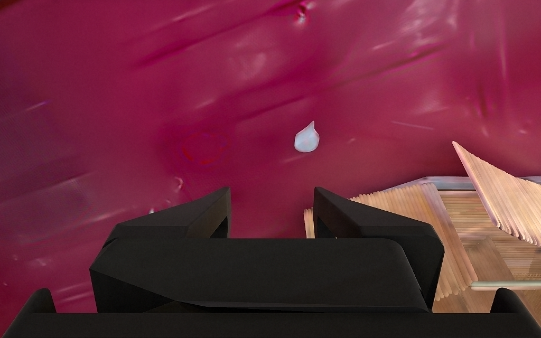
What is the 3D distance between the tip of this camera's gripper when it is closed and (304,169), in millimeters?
48

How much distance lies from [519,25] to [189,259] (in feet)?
0.574

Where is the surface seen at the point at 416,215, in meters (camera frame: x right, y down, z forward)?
(0.069, 0.022, 0.203)

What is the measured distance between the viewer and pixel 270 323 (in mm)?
78

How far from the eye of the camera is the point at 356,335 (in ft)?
0.248

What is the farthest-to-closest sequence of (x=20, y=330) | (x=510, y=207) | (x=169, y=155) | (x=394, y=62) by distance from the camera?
(x=169, y=155), (x=394, y=62), (x=510, y=207), (x=20, y=330)

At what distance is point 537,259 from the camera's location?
245 millimetres

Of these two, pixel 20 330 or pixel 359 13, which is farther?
pixel 359 13

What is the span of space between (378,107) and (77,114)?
0.144 m

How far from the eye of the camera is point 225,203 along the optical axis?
0.521 ft

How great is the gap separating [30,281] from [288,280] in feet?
0.779

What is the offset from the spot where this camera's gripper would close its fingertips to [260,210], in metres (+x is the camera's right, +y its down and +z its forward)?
(-0.006, 0.009, 0.057)

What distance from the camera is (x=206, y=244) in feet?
0.320

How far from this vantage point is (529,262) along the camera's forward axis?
247mm

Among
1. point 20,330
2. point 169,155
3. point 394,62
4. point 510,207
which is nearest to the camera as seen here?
point 20,330

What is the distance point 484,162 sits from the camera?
207mm

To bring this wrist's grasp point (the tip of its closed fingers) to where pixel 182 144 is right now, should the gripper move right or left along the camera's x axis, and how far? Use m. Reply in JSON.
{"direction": "left", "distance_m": 0.045}

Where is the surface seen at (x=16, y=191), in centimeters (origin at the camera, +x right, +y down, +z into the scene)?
(-13.6, 1.2, 23.0)

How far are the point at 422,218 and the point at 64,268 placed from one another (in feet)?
0.683

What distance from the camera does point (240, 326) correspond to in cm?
7.7

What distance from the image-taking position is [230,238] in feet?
0.323

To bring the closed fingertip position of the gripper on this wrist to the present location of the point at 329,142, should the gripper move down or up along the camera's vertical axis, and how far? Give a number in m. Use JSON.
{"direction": "up", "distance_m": 0.027}

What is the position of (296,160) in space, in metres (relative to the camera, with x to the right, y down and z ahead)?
(0.013, -0.004, 0.220)

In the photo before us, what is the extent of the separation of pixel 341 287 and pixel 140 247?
45 millimetres

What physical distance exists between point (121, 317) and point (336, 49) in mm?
149

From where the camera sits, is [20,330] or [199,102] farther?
[199,102]

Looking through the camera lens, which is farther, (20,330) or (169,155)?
(169,155)
